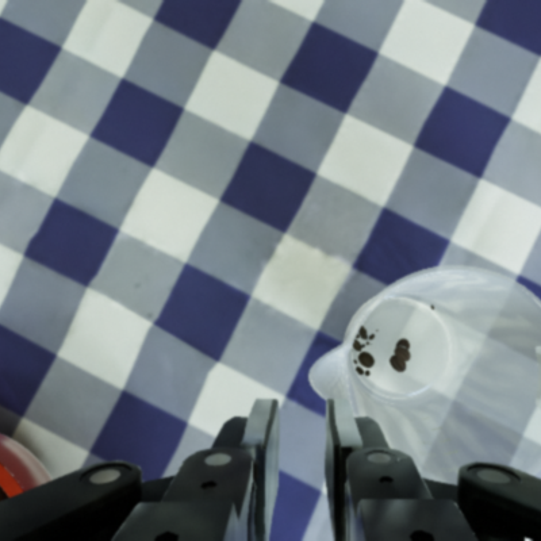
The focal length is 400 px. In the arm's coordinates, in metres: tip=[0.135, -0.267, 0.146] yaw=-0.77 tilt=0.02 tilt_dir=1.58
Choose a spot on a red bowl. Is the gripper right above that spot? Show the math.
Red bowl: at (19, 475)
Going straight down, the gripper lands at: (306, 362)
Error right in the image: about -0.133 m
Error up in the image: about -0.045 m
Image right, in the arm's axes = (cos(yaw), sin(yaw)) = (cos(-0.77), sin(-0.77)) = (0.718, -0.696)
Image up, in the arm's axes = (-sin(yaw), cos(yaw)) = (0.696, 0.718)
Move = error right * image right + error up * image up = -0.133 * (0.718, -0.696) + (-0.045) * (0.696, 0.718) = (-0.127, 0.060) m
Target = tip + move = (0.135, -0.267) + (-0.127, 0.060) = (0.008, -0.207) m
Distance to move = sqrt((-0.127)^2 + 0.060^2) = 0.140 m
Lined up (within 0.02 m)? 0.140 >= 0.02, so no
